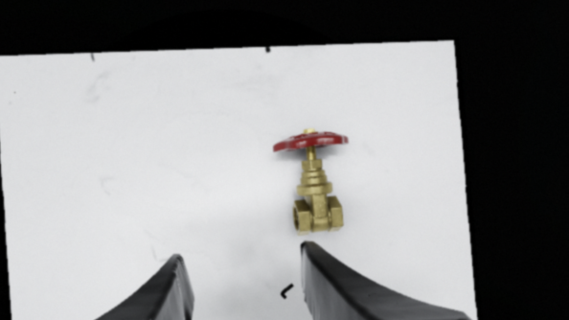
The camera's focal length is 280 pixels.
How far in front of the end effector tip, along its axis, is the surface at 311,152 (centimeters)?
7.9
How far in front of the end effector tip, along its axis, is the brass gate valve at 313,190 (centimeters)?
6.5
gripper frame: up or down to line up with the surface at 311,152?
up
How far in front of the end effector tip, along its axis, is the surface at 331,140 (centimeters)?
6.0
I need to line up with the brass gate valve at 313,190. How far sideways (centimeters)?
right 4.8
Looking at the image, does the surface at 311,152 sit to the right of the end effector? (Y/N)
Y.
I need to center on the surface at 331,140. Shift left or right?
right
